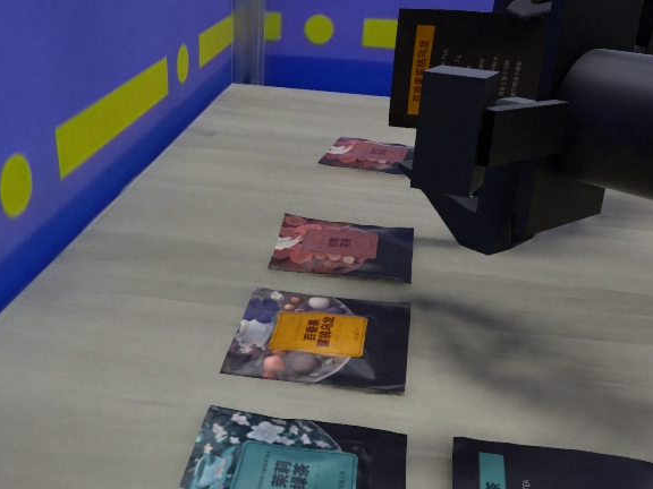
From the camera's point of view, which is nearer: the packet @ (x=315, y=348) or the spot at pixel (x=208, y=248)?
The packet @ (x=315, y=348)
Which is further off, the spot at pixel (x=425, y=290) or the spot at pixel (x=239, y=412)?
The spot at pixel (x=425, y=290)
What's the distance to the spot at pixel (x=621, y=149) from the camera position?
Approximately 29.0 cm
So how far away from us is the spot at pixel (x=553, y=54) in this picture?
Approximately 29.9 cm
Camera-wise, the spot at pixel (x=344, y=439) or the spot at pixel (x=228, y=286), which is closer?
The spot at pixel (x=344, y=439)
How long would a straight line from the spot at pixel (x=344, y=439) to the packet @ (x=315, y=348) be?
Approximately 6.9 cm
